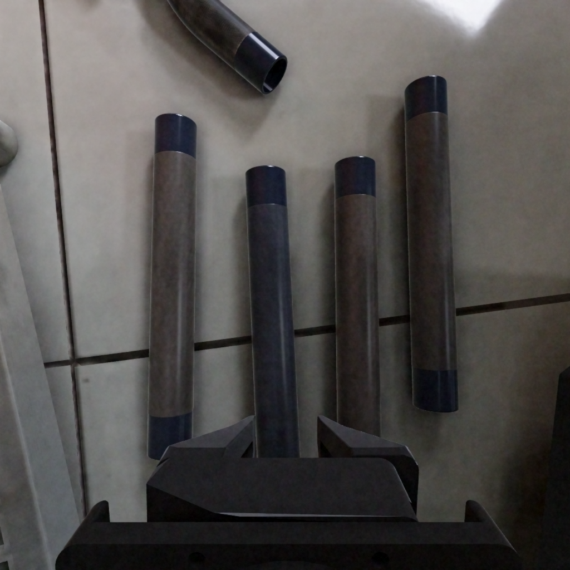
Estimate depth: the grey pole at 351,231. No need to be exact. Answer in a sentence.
In this image, the depth of the grey pole at 351,231 is roughly 8 inches.
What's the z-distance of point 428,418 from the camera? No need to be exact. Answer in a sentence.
The distance from the camera to point 428,418 is 8 inches.
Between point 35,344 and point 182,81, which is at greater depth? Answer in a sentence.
Between point 35,344 and point 182,81, the one lying at greater depth is point 182,81.
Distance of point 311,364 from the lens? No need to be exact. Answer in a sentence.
The depth of point 311,364 is 8 inches.
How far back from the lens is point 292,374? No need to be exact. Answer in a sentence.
Seen from the camera, point 292,374 lies at a depth of 7 inches.
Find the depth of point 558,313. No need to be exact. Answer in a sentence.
The z-distance from the camera to point 558,313 is 8 inches.
